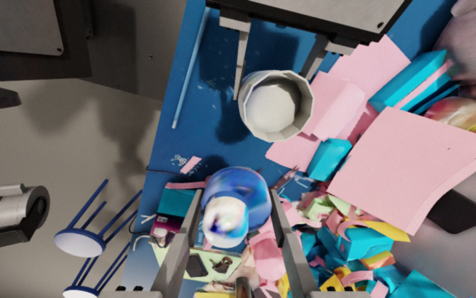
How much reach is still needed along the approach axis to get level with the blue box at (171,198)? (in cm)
16.4 centimetres from the fingertips.
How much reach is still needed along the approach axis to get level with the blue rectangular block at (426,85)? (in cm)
17.2 centimetres from the fingertips.
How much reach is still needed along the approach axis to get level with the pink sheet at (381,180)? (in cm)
13.7 centimetres from the fingertips.
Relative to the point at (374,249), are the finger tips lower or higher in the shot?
In the shot, the finger tips appear higher than the point at (374,249).
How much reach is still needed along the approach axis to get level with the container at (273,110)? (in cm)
2.7 centimetres from the fingertips.
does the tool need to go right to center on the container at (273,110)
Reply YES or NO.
YES
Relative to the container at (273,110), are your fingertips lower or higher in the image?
The fingertips are lower in the image.
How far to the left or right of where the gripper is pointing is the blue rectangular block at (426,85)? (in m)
Roughly 0.328 metres right.
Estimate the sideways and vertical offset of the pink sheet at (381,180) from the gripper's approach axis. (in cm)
It's 30.1 centimetres right and 9.4 centimetres down.
